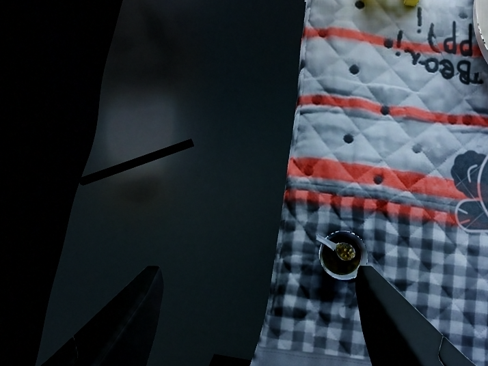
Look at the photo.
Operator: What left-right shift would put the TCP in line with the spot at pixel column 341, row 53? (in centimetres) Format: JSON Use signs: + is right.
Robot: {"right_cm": 8}
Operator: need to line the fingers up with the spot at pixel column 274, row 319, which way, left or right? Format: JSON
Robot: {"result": "right"}
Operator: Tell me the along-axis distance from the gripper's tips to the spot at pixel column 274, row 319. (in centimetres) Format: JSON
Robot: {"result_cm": 12}
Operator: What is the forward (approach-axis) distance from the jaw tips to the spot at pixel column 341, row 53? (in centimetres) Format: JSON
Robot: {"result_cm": 29}
